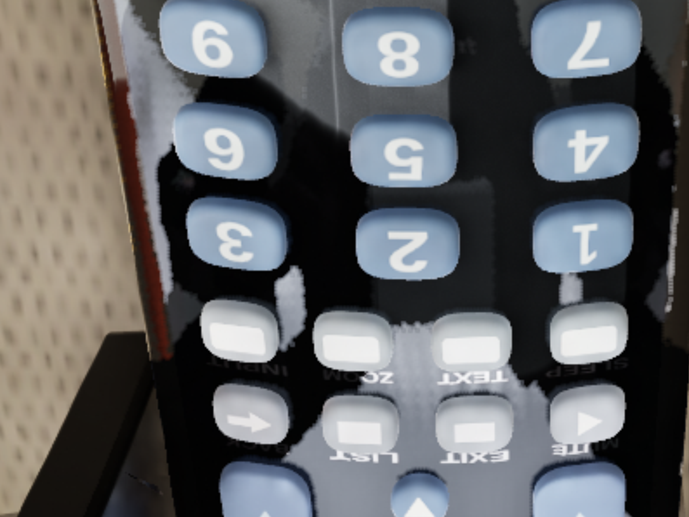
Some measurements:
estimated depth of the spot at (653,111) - 12.0 centimetres
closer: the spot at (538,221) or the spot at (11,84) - the spot at (538,221)
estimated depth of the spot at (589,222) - 12.3 centimetres
